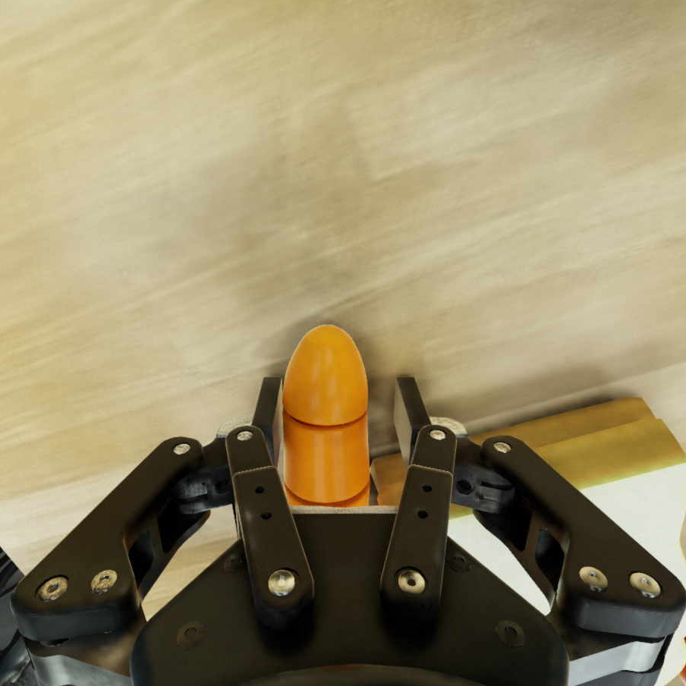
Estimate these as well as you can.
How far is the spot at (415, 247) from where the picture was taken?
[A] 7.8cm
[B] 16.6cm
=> B
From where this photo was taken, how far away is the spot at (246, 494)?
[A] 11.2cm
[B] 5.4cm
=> A
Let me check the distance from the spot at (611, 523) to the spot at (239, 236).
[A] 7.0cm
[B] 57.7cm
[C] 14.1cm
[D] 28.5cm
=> C
